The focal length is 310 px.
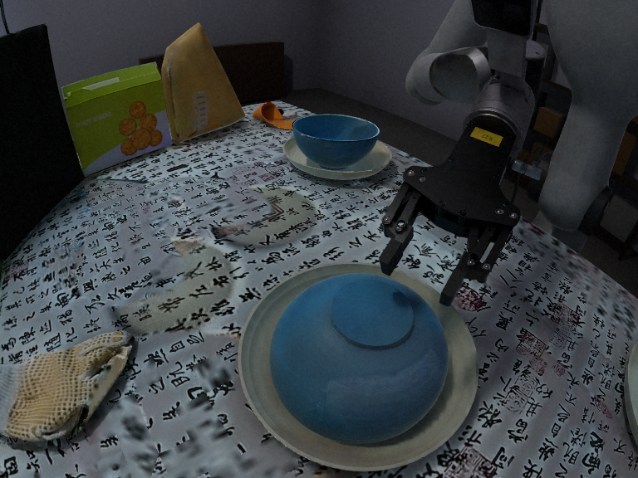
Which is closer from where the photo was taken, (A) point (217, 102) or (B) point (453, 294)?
(B) point (453, 294)

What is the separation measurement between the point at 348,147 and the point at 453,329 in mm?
310

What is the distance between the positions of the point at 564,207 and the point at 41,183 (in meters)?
0.908

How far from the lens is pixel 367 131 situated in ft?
1.794

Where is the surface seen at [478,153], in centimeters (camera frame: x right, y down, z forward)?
(12.1, -6.5, 20.8)

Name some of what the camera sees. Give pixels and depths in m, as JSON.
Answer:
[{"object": "green snack box", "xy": [115, 104], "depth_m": 0.485}, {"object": "white yellow work glove", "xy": [64, 378], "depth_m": 0.186}, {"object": "tan package", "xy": [183, 74], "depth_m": 0.539}, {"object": "blue bowl", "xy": [347, 387], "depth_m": 0.177}]

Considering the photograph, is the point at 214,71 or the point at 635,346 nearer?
the point at 635,346

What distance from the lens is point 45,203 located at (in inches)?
15.79

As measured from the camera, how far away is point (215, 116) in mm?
647

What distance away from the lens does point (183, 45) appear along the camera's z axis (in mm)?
512

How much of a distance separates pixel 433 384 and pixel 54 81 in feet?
2.330

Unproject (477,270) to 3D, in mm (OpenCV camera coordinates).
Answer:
(97, 20, 172)

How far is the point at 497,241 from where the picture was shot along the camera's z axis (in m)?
0.174

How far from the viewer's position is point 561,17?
26.3cm

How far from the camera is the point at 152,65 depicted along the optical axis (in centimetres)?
51.4

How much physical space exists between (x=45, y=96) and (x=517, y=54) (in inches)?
26.40

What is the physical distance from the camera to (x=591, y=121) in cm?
32.3

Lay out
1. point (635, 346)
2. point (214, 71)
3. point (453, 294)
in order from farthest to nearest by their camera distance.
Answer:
point (214, 71)
point (635, 346)
point (453, 294)
